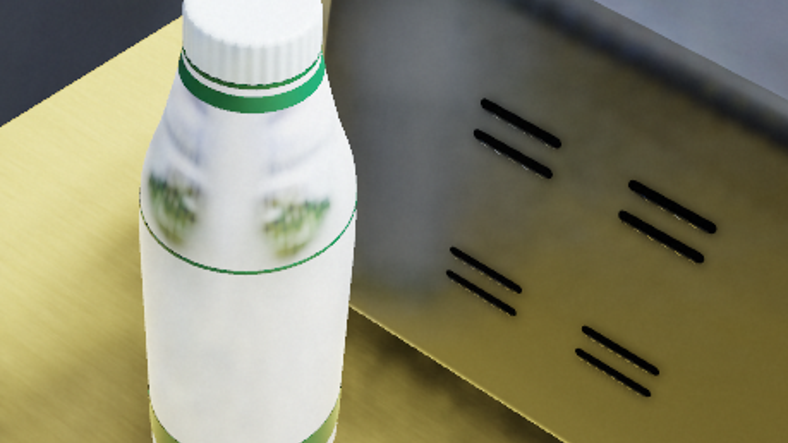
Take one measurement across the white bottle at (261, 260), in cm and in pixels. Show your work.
Real size ≈ 6.1 cm
Edge pixels: (140, 260), (351, 260)
Apparent size = 351 - 140 = 211 px
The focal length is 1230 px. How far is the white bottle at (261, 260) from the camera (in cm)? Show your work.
Depth = focal length × real size / apparent size = 1230 × 6.1 / 211 = 35.6 cm
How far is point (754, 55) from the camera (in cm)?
33.5
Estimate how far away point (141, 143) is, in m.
0.544
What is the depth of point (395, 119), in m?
0.387
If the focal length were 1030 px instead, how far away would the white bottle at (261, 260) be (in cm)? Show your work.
Depth = focal length × real size / apparent size = 1030 × 6.1 / 211 = 29.8 cm
